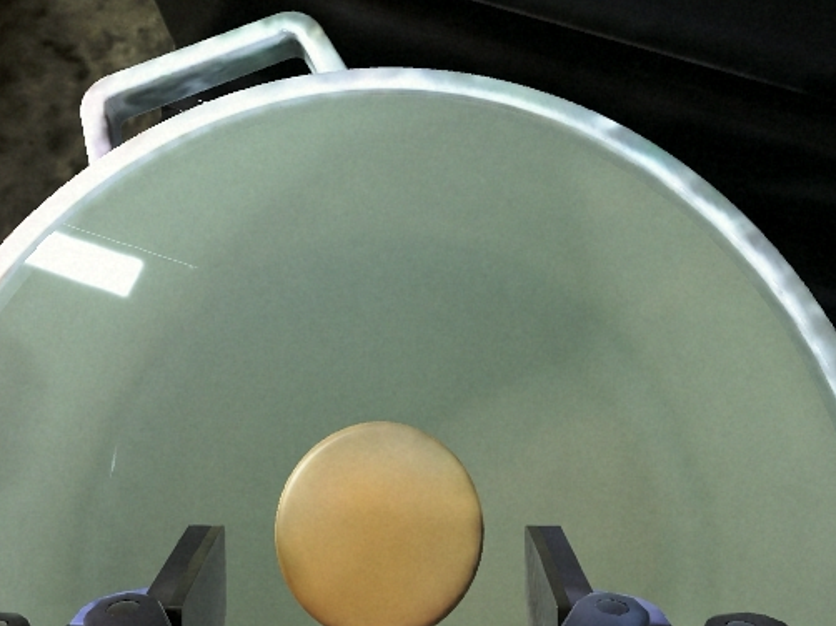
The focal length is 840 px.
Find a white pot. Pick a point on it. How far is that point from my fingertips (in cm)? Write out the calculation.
Where the fingertips would meet: at (376, 557), depth ≈ 18.4 cm
White pot: at (248, 47), depth ≈ 25.6 cm
Forward = object depth − fingertip depth = 25.6 − 18.4 = 7.2 cm
Right of the fingertips ≈ -4.1 cm
Down from the fingertips ≈ -12.9 cm
Distance = √(forward² + right² + down²) = √(7.2² + (-4.1)² + (-12.9)²) = 15.3 cm
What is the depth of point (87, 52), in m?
0.46
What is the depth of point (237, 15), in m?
0.32
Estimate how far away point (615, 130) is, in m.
0.23
